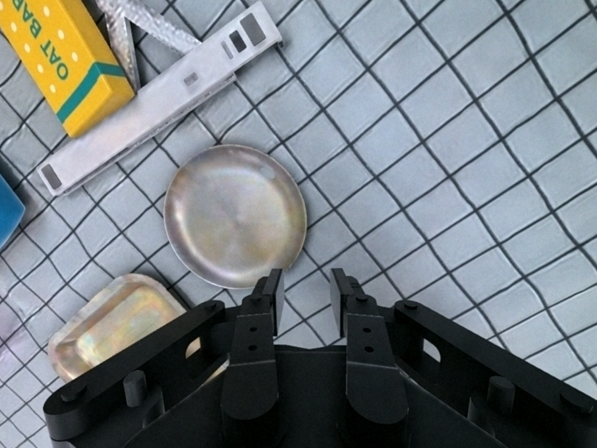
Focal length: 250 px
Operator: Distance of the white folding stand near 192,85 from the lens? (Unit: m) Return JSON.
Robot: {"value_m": 0.211}
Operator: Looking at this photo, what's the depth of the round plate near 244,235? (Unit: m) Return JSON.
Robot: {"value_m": 0.249}
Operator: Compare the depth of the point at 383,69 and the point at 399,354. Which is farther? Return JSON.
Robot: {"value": "point at 383,69"}
